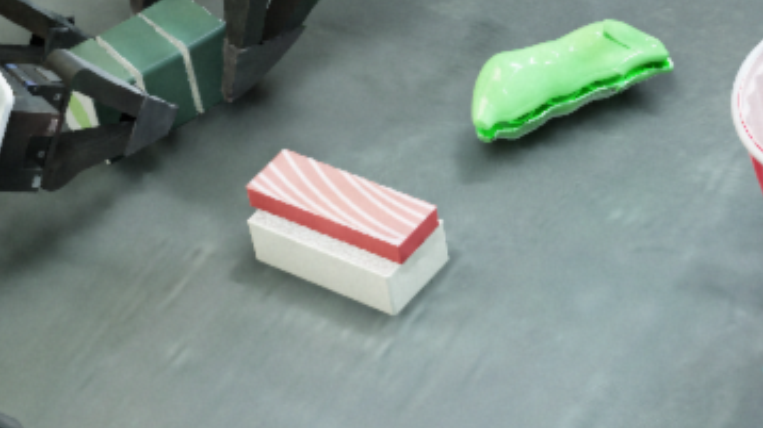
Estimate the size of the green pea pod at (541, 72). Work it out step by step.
Physical size ~ 7.7 cm
Edges: (473, 99), (643, 32)
Size in pixels = sqrt((643 - 473)**2 + (99 - 32)**2) = 183 px
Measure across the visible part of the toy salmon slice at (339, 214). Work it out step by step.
Physical size ~ 2.8 cm
Edges: (330, 238), (355, 174)
Size in pixels = sqrt((355 - 330)**2 + (238 - 174)**2) = 69 px
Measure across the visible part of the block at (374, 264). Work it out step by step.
Physical size ~ 7.5 cm
Edges: (258, 257), (438, 268)
Size in pixels = sqrt((438 - 258)**2 + (268 - 257)**2) = 180 px
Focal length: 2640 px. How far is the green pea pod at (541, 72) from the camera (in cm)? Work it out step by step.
Depth = focal length * physical size / size in pixels = 2640 * 7.7 / 183 = 111.1 cm
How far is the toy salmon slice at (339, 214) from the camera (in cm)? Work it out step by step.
Depth = focal length * physical size / size in pixels = 2640 * 2.8 / 69 = 107.1 cm
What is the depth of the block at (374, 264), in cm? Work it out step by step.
Depth = focal length * physical size / size in pixels = 2640 * 7.5 / 180 = 110.0 cm
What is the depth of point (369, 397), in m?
1.006
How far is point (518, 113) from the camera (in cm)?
107.1
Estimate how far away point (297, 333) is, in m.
1.035
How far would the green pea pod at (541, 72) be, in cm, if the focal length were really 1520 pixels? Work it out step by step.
Depth = focal length * physical size / size in pixels = 1520 * 7.7 / 183 = 64.0 cm
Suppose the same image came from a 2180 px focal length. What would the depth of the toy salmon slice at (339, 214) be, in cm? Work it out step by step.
Depth = focal length * physical size / size in pixels = 2180 * 2.8 / 69 = 88.5 cm
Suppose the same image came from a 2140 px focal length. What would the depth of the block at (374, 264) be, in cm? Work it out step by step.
Depth = focal length * physical size / size in pixels = 2140 * 7.5 / 180 = 89.2 cm
